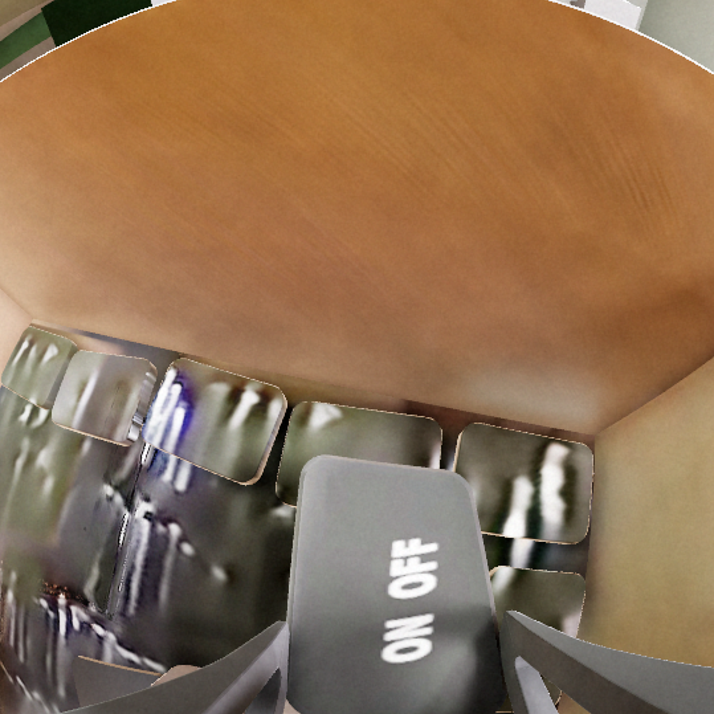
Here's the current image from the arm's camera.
**Question:** I need to know which of the dark rounded rectangular slab at x=506, y=473 and pixel x=366, y=620 is farther from the camera.
**Answer:** The dark rounded rectangular slab at x=506, y=473.

**Question:** Give me the range from the camera to pixel x=294, y=162.
**Answer:** 97 millimeters.

**Question:** Find the real distance, not the image one, between pixel x=522, y=209 and the dark rounded rectangular slab at x=506, y=473.
**Answer:** 151 millimeters.

**Question:** the depth at pixel x=190, y=364?
**Answer:** 233 millimeters.

